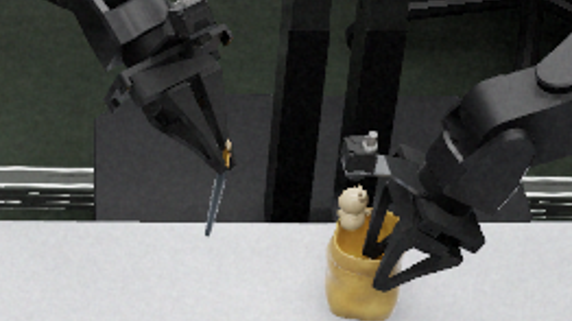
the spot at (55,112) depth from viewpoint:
2.81 m.
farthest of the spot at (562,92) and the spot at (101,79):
The spot at (101,79).
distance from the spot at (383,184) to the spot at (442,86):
1.55 m.
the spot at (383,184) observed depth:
1.43 m.
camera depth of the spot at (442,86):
2.96 m.
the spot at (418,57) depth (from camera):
3.02 m.
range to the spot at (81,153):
2.73 m.
